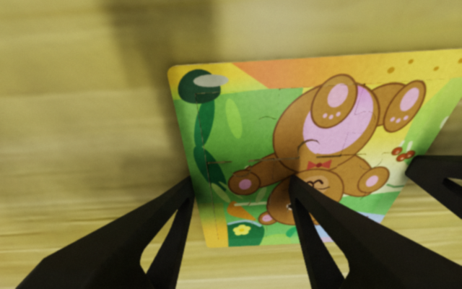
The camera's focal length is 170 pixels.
How much should the hand move up or down, in its own frame, to line up with the spot at pixel <438, 149>? Answer in metres. Positive means down.
=> -0.024
Give the two-axis move, ignoring depth, that centers the gripper on the spot at pixel <459, 248>. Answer in metres. Positive means left and down.
=> -0.226, 0.097
How much further along its pointing direction must the tool tip go to reach the level of the spot at pixel <281, 259>? Answer in metres.
=> 0.008
Which way is the spot at pixel <281, 259>, left or right of the gripper jaws?
=> right
sideways move needed to align with the spot at pixel <438, 149>? Answer in metres. Positive means left.
=> -0.126
Work out how far the spot at pixel <438, 149> is from the camera's viewpoint. Answer in metres.
=> 0.108
Ignoring left-right and up-down, how far ahead of the fingers along the gripper's pointing direction is the spot at pixel <459, 248>? Answer in metres.
=> 0.019
